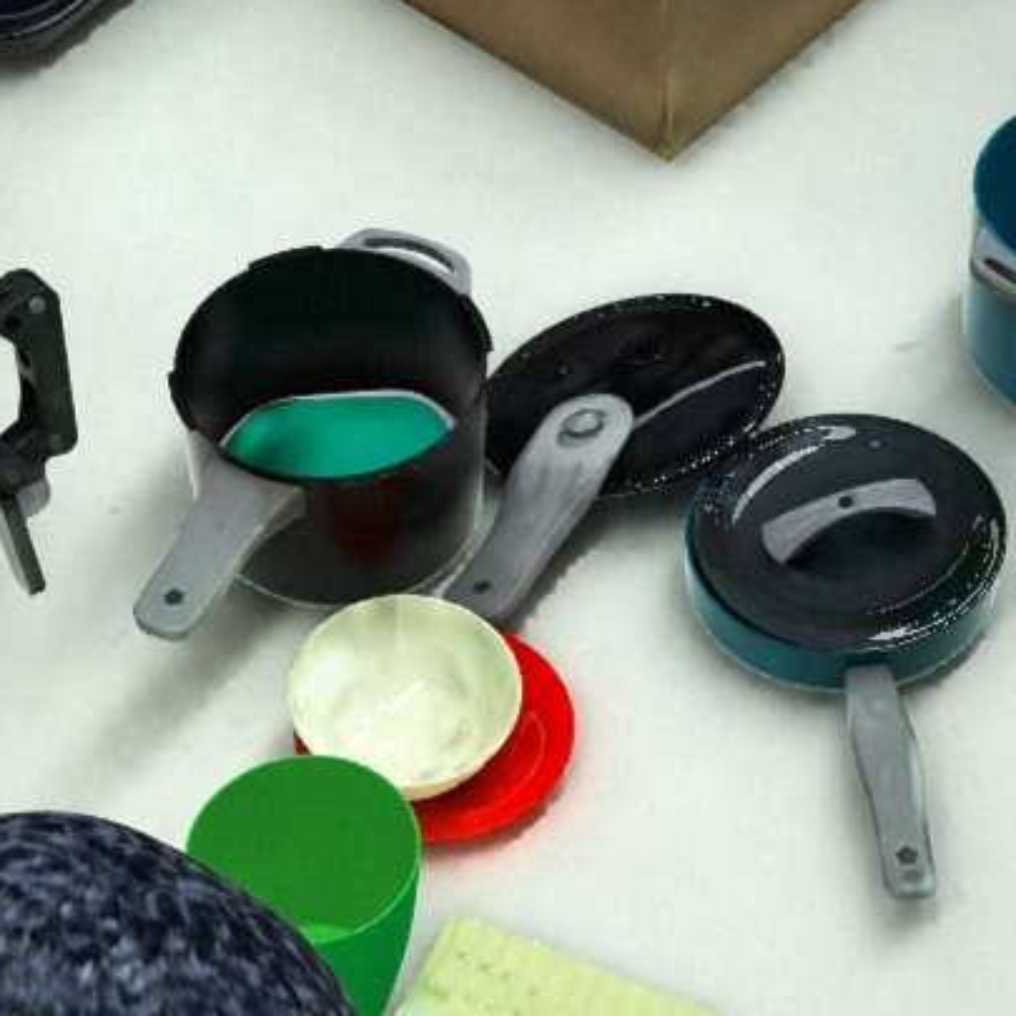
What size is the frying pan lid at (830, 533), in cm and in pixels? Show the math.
Actual span ~ 11.1 cm
Opposite edges: (694, 533), (1008, 533)
Span in pixels = 1008 - 694 = 314 px
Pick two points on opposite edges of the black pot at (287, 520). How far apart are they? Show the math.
Actual span ~ 14.3 cm
Opposite edges: (300, 604), (356, 231)
Span in pixels = sqrt((356 - 300)**2 + (604 - 231)**2) = 377 px
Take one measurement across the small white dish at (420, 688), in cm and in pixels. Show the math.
Actual span ~ 7.9 cm
Opposite edges: (304, 641), (506, 737)
Span in pixels = sqrt((506 - 304)**2 + (737 - 641)**2) = 224 px
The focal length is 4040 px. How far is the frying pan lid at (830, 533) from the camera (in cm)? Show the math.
Distance = focal length * actual span / span in pixels = 4040 * 11.1 / 314 = 142.8 cm
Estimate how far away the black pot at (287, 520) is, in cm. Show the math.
Distance = focal length * actual span / span in pixels = 4040 * 14.3 / 377 = 153.2 cm
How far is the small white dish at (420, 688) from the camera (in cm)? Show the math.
Distance = focal length * actual span / span in pixels = 4040 * 7.9 / 224 = 142.5 cm
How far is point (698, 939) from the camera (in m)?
1.380
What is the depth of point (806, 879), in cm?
139.4
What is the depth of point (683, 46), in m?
1.595
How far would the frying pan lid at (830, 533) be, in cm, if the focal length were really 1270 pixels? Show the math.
Distance = focal length * actual span / span in pixels = 1270 * 11.1 / 314 = 44.9 cm
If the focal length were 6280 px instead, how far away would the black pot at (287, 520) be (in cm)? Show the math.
Distance = focal length * actual span / span in pixels = 6280 * 14.3 / 377 = 238.2 cm
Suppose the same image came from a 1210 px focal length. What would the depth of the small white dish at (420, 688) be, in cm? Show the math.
Distance = focal length * actual span / span in pixels = 1210 * 7.9 / 224 = 42.7 cm
